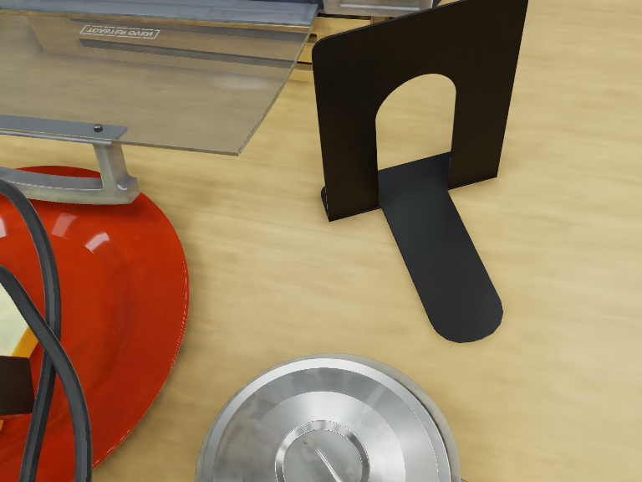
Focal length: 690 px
From the viewpoint of this photo, the black metal bookend at [403, 191] is 18.8 in away.
The estimated depth of the metal pot at [446, 430] from the camera is 12.6 in.
Relative to the camera, pixel [337, 9] sits at a depth of 19.2 in.
Pixel [273, 155] lies at roughly 20.2 in from the camera.
The camera is separated from pixel [394, 168] by 19.3 in.
Measured in 3D, the distance from the black metal bookend at [403, 191] to the metal pot at [446, 430] is 7.8 in.
